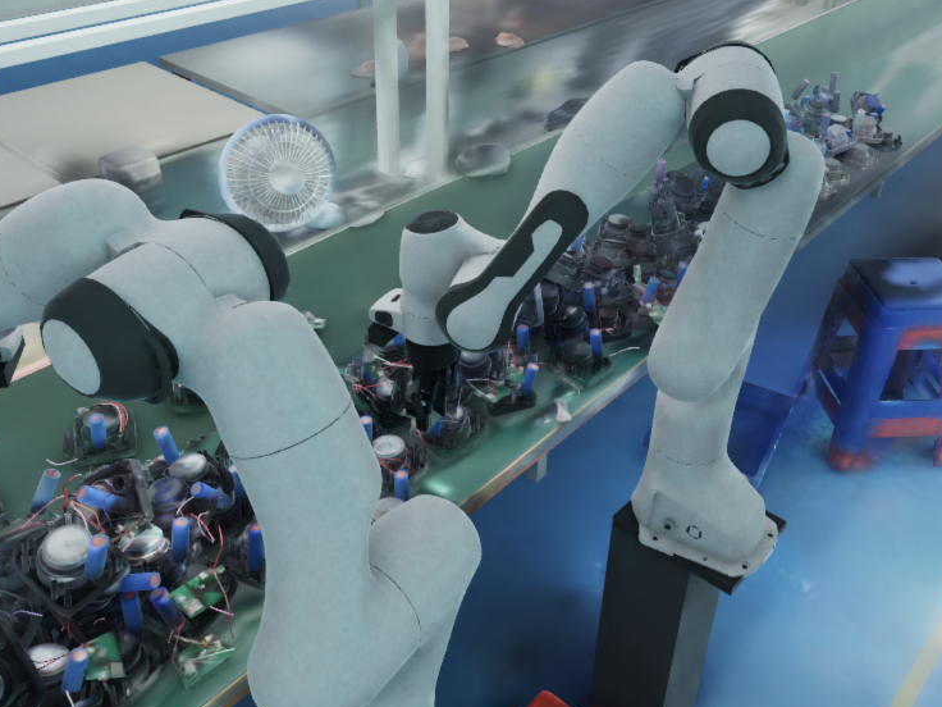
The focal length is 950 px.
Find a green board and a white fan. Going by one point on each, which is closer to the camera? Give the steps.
Green board: pixel (188, 660), depth ~ 117.5 cm
White fan: pixel (297, 165), depth ~ 206.7 cm
Depths: 117.5 < 206.7
Answer: green board
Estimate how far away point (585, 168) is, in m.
1.101
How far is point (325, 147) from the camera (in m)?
2.069
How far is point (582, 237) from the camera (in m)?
1.759
